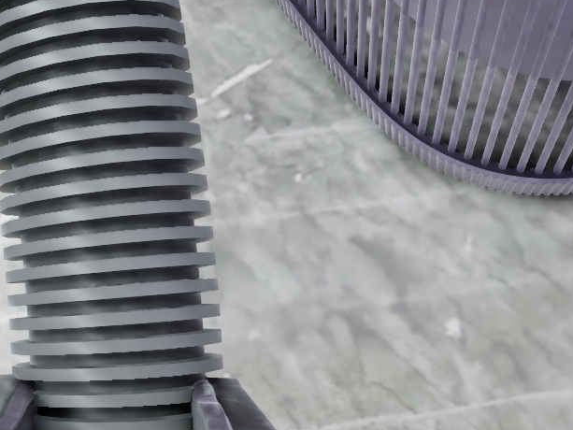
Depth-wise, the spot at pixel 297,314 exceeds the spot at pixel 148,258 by 29.1 cm.
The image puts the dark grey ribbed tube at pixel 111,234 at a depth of 13.2 cm.
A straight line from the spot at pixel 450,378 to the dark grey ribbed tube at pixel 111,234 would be 29.8 cm long.
